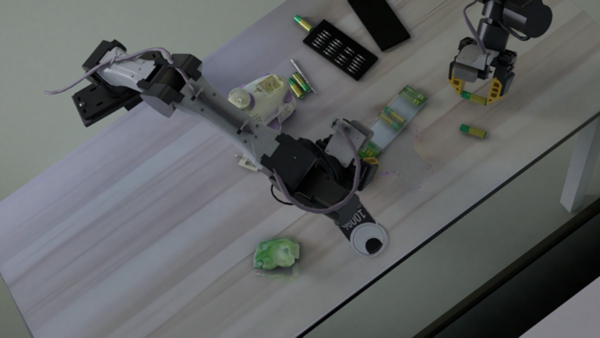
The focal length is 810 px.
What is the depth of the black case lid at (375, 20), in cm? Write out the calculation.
Physical size ≈ 6.4 cm
Opposite edges: (365, 28), (391, 9)
Size in pixels = √((391 - 365)² + (28 - 9)²) = 32 px
Distance from the camera = focal length × physical size / size in pixels = 810 × 6.4 / 32 = 162.0 cm
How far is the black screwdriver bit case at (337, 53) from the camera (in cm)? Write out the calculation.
Physical size ≈ 6.7 cm
Opposite edges: (331, 63), (349, 37)
Size in pixels = √((349 - 331)² + (63 - 37)²) = 32 px
Distance from the camera = focal length × physical size / size in pixels = 810 × 6.7 / 32 = 169.6 cm
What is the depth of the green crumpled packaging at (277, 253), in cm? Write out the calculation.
Physical size ≈ 8.2 cm
Opposite edges: (255, 253), (299, 253)
Size in pixels = 299 - 255 = 44 px
Distance from the camera = focal length × physical size / size in pixels = 810 × 8.2 / 44 = 151.0 cm
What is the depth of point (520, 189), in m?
2.193
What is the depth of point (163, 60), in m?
1.387
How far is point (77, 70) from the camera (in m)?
2.641
